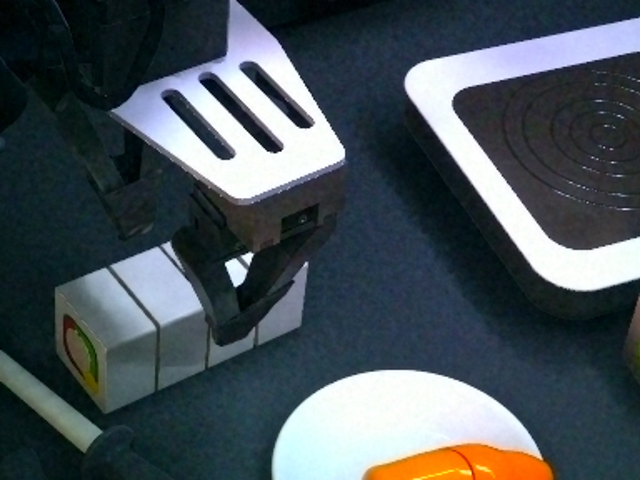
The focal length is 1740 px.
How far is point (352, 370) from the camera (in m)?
0.676
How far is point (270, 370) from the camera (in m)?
0.670
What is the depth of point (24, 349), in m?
0.661
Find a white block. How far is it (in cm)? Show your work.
Pixel: (174, 317)
Edge pixels: (141, 253), (190, 376)
Span in the image = sqrt((190 - 141)**2 + (376 - 253)**2) = 132 px
Actual span ~ 5.0 cm
Depth = focal length * actual span / span in the image = 1740 * 5.0 / 132 = 65.9 cm
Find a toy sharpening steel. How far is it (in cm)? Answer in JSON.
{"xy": [114, 445], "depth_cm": 60.9}
